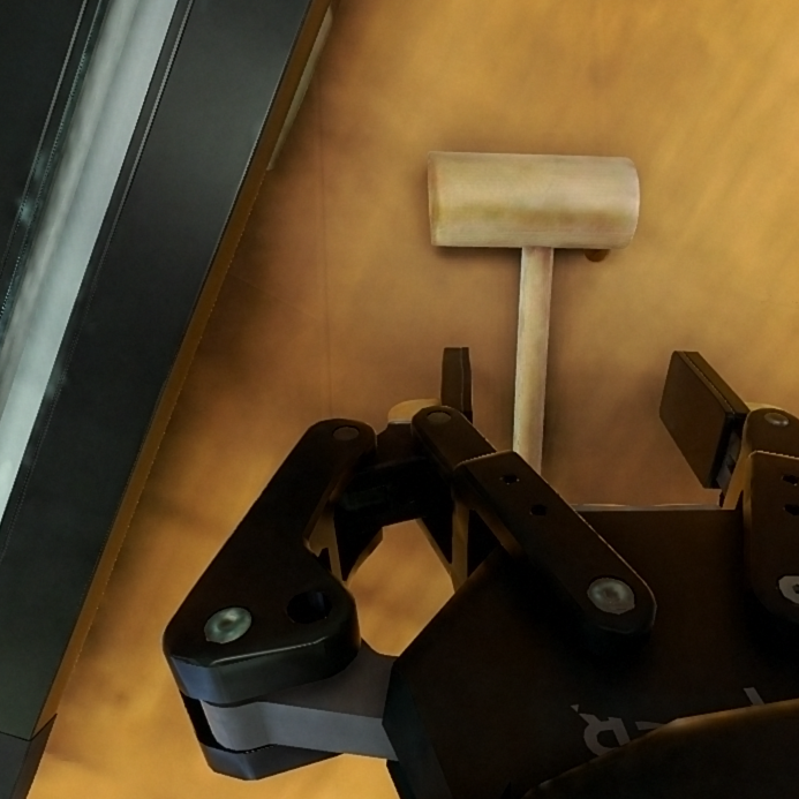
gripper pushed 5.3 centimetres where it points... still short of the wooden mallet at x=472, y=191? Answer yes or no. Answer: no
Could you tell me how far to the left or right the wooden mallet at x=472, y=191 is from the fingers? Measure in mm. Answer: left: 25 millimetres
